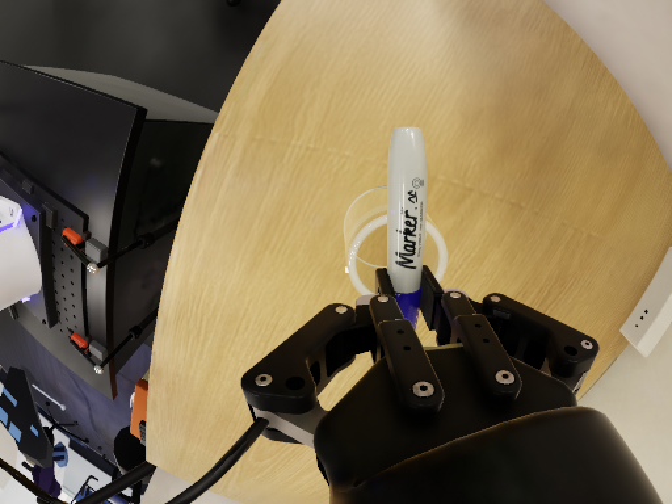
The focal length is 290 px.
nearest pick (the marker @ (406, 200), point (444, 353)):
point (444, 353)
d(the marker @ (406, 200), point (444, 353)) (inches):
3
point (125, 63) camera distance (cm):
82
